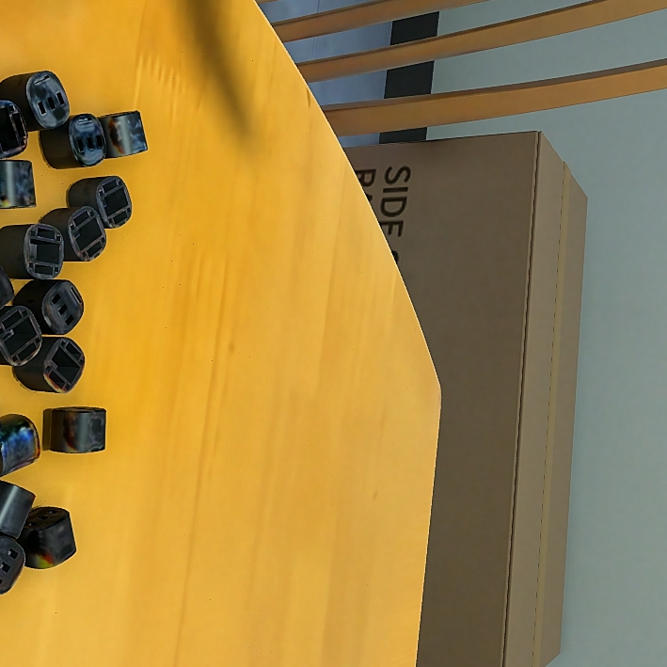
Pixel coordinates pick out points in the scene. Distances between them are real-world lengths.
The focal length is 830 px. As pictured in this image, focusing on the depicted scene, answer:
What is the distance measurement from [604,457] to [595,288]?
0.38 meters

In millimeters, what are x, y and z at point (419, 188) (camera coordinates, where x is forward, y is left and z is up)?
(1566, -160, 271)

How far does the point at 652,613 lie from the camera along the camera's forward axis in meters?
1.70

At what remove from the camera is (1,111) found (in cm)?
22.7

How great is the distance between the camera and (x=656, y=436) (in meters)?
1.76

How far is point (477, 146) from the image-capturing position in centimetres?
152.3

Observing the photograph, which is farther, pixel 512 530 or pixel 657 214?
pixel 657 214

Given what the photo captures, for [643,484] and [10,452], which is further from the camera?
[643,484]

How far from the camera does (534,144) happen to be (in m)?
1.47

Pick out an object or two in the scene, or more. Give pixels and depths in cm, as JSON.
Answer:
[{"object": "black housing", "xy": [71, 425], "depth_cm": 25.1}, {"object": "wooden chair", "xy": [413, 116], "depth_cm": 93.9}]

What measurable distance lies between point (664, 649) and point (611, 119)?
3.804 ft

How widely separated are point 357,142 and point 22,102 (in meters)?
1.91

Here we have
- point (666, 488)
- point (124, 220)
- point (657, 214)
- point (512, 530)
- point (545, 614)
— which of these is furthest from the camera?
point (657, 214)

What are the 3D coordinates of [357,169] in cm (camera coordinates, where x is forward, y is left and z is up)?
(163.3, -4.8, 32.0)

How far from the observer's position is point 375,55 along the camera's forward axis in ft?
2.98

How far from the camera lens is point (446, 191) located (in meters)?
1.54

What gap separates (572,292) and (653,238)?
0.27 m

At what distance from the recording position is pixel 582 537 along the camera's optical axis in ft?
5.86
